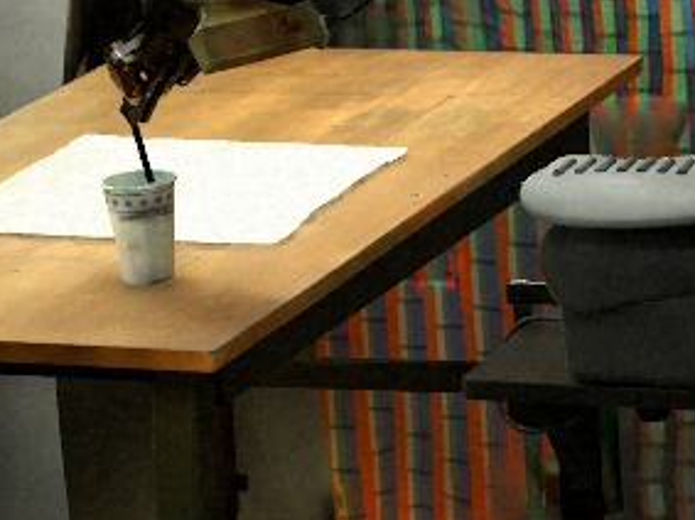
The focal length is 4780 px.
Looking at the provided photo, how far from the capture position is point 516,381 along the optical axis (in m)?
4.29

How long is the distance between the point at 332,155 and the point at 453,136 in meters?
0.14

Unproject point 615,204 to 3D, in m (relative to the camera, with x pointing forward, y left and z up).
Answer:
(4.172, -0.233, 0.048)

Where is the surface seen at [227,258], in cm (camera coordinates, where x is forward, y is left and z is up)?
(444.5, 11.2, 0.1)

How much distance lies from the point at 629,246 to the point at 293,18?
1.179 feet

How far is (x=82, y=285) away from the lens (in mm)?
4380

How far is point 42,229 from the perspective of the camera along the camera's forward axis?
458.6cm

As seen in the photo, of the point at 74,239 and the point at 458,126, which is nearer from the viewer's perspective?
the point at 74,239

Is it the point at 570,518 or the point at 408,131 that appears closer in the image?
the point at 408,131

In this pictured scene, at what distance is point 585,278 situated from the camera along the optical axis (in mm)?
4216

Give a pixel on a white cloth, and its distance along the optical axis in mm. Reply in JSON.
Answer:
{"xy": [259, 185], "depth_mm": 4714}

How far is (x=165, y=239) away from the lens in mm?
4362

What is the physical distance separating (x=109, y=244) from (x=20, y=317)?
0.26 metres

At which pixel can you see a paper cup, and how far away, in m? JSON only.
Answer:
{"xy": [131, 202], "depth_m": 4.340}

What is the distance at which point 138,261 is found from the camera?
14.307ft

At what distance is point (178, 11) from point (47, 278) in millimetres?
325

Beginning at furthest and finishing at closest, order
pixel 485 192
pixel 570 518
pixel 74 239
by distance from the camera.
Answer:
pixel 570 518 → pixel 485 192 → pixel 74 239

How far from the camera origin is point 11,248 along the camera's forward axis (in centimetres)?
453.3

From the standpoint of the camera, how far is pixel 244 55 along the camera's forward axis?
4191 millimetres
